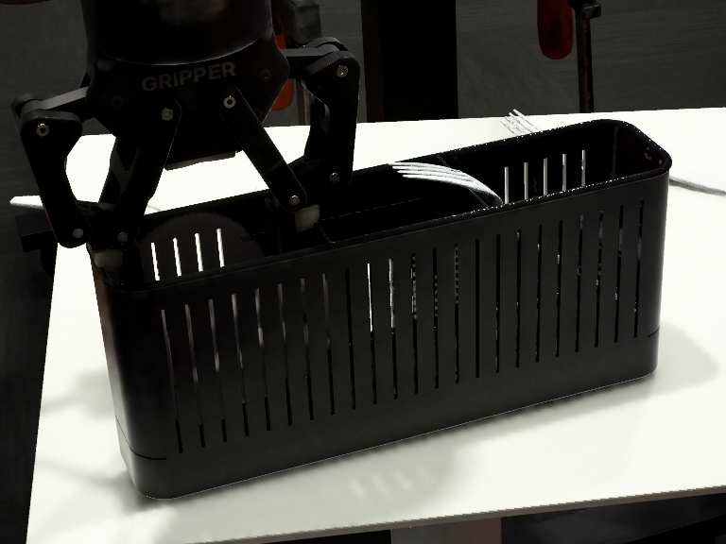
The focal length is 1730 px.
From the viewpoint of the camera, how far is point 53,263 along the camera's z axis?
2305mm

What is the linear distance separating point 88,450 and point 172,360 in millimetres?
98

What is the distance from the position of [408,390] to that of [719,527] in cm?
96.3

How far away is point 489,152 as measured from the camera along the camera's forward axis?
80.0 cm

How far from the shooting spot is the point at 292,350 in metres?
0.74

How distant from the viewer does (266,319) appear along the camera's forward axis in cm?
73.0

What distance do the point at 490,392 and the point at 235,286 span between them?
0.471 ft

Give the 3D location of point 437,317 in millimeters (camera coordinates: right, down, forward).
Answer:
(33, 20, 763)

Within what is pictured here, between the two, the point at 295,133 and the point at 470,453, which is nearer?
the point at 470,453

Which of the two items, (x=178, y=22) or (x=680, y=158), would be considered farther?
(x=680, y=158)

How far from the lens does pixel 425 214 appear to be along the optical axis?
2.636 feet

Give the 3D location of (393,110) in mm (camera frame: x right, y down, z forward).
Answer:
(24, -127, 1360)

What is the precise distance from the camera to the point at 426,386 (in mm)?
779

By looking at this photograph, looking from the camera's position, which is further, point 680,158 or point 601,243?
point 680,158

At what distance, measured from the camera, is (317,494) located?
2.488 feet

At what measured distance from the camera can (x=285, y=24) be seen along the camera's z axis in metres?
1.21

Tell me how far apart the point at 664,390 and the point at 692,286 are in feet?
0.33
